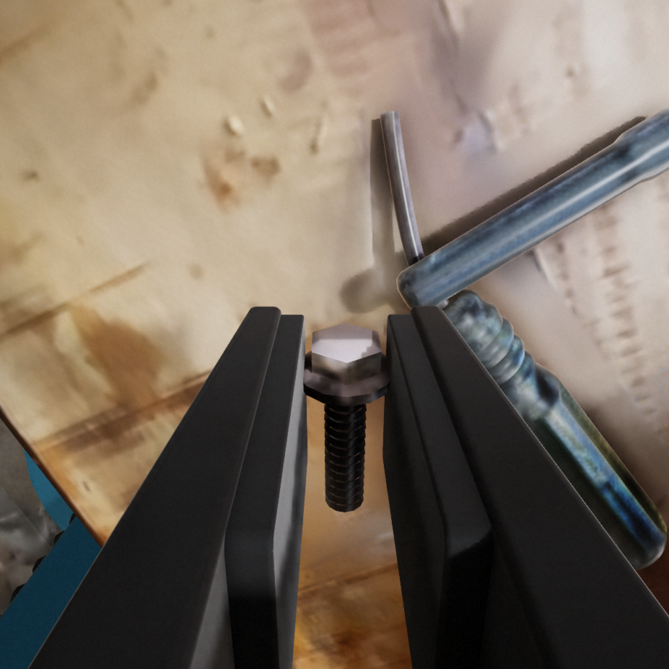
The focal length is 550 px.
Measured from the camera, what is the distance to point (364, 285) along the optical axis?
0.166 metres

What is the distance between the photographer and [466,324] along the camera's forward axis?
146 millimetres

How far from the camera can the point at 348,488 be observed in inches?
3.06

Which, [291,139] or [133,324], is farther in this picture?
[133,324]

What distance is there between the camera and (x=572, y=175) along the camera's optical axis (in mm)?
135

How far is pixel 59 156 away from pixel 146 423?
89mm

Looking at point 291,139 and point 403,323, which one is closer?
point 403,323

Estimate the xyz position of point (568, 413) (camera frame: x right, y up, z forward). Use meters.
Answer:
(0.065, -0.022, 0.154)

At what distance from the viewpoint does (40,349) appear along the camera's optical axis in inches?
7.22

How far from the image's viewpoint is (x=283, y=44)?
0.143 m

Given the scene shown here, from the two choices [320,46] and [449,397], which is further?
[320,46]

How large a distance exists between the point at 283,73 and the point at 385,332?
0.260 feet

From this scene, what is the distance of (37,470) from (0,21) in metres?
1.095

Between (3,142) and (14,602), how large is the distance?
740 millimetres

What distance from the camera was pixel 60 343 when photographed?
0.597ft

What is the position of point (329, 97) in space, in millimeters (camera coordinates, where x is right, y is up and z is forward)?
(-1, 64, 147)

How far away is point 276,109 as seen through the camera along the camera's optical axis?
5.87 inches

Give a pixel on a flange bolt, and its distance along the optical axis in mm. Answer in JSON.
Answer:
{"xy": [331, 365], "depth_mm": 66}
